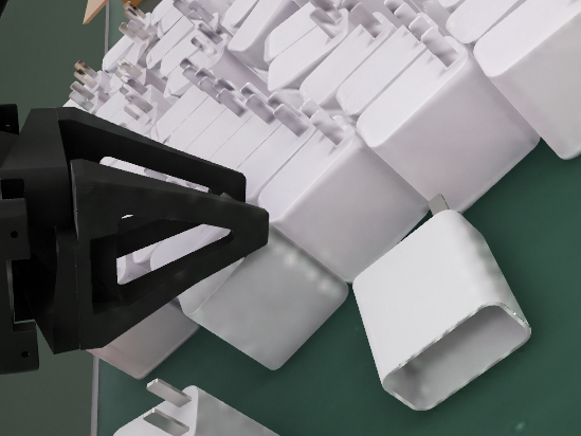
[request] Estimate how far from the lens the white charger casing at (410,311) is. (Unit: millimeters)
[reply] 300 mm.
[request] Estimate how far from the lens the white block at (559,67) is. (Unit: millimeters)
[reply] 298 mm.
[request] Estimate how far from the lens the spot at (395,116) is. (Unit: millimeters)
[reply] 329 mm.
